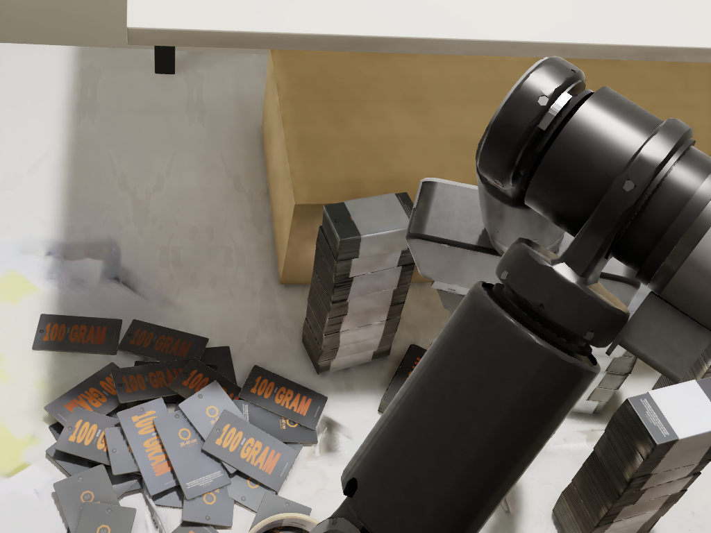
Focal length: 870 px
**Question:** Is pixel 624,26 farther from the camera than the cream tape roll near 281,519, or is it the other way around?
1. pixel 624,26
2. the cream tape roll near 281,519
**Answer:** 2

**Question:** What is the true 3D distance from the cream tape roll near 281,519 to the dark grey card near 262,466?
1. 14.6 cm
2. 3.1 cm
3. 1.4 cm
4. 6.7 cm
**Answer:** 4

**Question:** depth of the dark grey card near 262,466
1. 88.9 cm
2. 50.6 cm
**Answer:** 1

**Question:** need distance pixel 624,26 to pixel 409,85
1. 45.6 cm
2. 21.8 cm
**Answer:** 1

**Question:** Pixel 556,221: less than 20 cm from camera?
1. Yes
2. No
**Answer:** 2

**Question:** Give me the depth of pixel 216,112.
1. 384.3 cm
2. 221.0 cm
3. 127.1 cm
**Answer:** 3

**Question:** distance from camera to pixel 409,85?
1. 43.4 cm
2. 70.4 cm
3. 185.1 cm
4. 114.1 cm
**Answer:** 4

